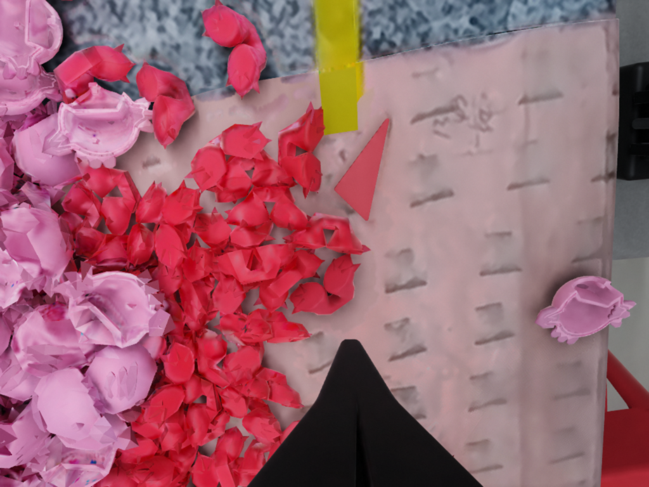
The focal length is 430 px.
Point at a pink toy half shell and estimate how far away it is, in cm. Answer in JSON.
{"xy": [575, 320], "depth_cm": 18.7}
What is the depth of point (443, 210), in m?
0.180
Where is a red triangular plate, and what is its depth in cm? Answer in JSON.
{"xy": [362, 187], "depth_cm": 17.6}
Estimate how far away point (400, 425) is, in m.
0.072
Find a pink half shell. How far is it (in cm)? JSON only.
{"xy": [103, 116], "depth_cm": 16.9}
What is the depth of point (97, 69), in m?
0.165
